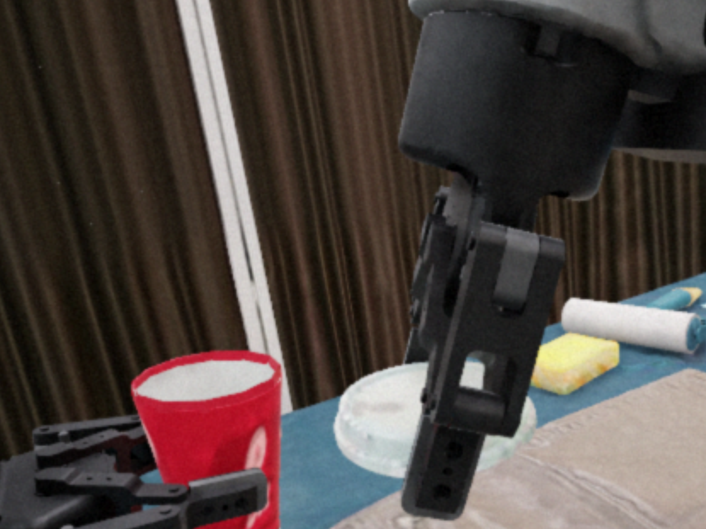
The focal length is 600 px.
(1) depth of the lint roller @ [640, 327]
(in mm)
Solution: 659 millimeters
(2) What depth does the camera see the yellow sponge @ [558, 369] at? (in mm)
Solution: 589 millimeters
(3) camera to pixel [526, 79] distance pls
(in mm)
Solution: 179 millimeters
